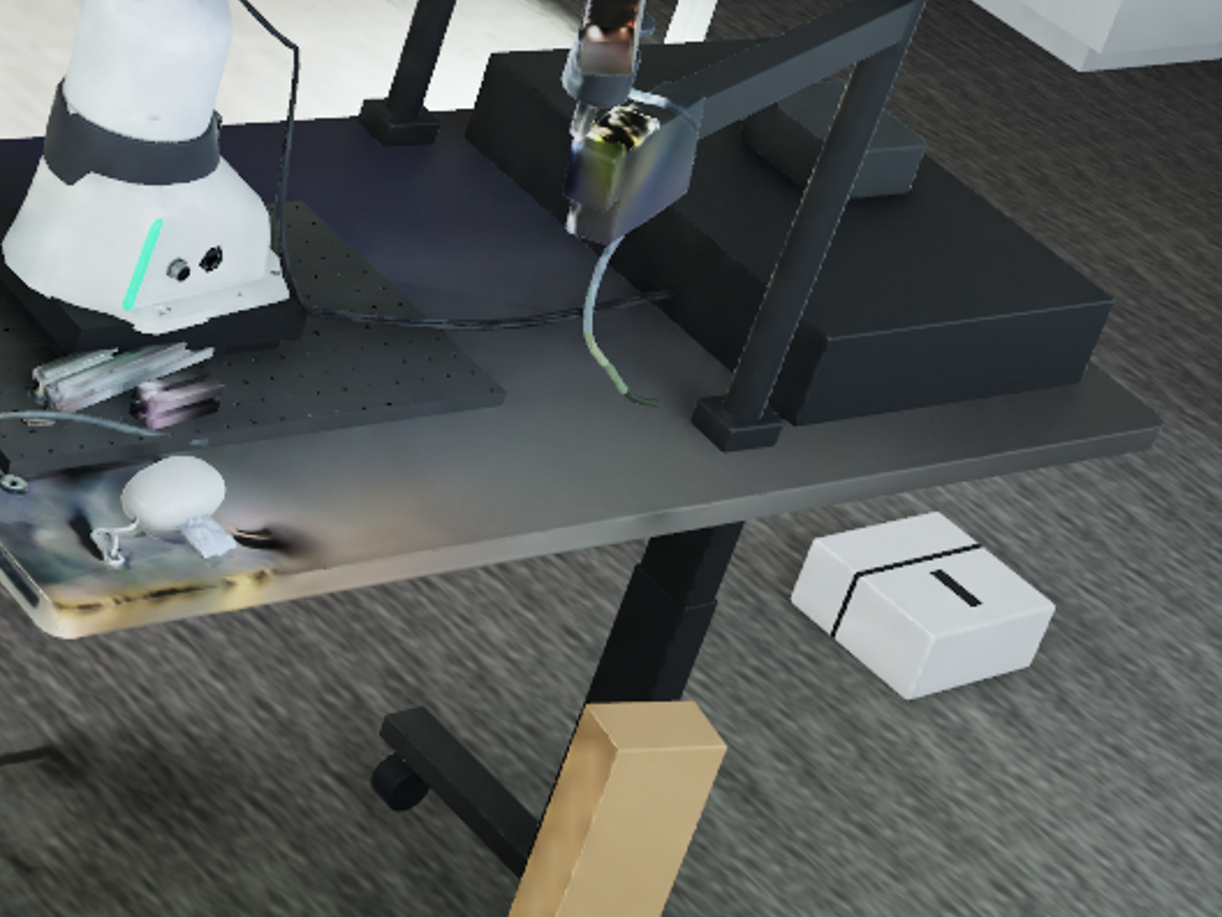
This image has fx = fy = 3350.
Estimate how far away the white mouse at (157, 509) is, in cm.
243.6
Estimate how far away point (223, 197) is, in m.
2.49
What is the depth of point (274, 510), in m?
2.42
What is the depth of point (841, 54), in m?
2.41
